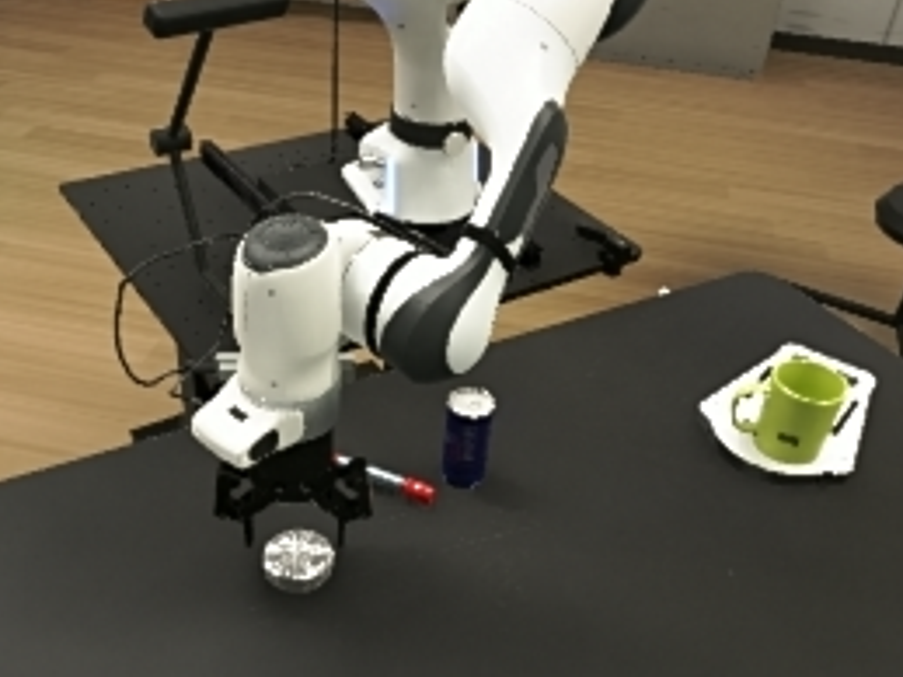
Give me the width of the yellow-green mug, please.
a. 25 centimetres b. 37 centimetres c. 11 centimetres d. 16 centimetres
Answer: c
